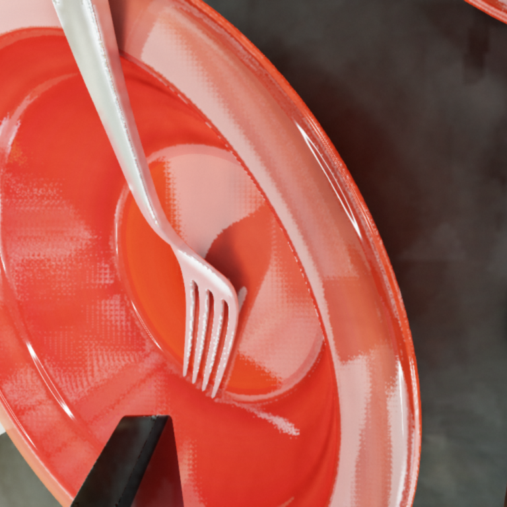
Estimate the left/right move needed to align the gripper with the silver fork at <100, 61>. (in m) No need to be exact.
Left 0.04 m.

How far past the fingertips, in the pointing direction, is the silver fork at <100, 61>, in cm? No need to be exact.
3 cm.

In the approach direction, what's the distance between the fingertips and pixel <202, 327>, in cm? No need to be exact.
9 cm.

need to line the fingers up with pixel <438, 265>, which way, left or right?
Right.

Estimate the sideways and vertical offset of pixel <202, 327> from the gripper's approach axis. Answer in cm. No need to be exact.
Left 4 cm, then down 3 cm.

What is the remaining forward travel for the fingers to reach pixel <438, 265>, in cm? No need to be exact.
5 cm.

